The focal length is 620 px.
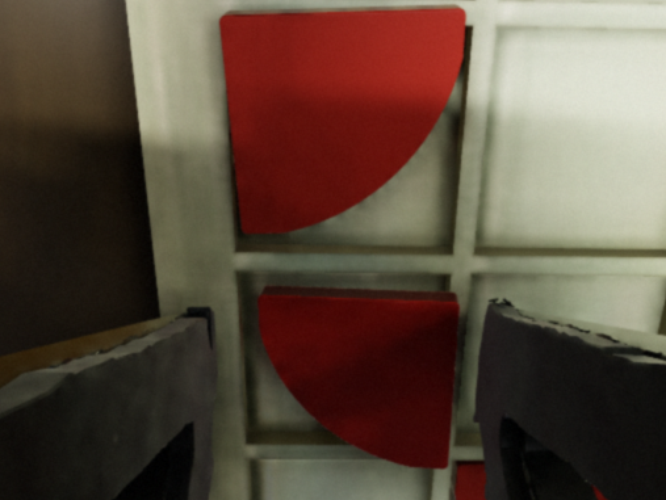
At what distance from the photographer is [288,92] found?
65 millimetres

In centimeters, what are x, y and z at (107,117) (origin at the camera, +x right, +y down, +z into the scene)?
(-2.7, -1.6, 7.4)

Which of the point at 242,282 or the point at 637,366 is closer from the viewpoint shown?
the point at 637,366

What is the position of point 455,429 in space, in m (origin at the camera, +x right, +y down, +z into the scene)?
(0.017, 0.025, 0.086)

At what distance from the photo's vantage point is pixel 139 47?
0.215 feet

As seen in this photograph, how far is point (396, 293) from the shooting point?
0.252 ft

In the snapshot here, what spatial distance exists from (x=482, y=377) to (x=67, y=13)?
0.062 m

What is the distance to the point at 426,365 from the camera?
7.8cm

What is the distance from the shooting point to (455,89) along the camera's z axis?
0.230 feet

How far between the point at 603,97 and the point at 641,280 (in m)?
0.025

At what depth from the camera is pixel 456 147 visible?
0.073 metres

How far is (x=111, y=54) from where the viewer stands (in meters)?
0.071

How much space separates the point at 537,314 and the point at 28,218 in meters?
0.063

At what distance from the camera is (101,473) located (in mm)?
37

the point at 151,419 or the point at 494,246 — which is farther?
the point at 494,246

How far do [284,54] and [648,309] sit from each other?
57 millimetres

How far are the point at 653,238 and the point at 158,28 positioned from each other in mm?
64

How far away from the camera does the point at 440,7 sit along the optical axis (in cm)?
6.2

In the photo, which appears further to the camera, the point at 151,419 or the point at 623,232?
the point at 623,232

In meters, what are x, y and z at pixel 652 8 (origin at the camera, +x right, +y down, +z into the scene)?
(0.033, -0.025, 0.065)

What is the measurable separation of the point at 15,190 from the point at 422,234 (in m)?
0.051
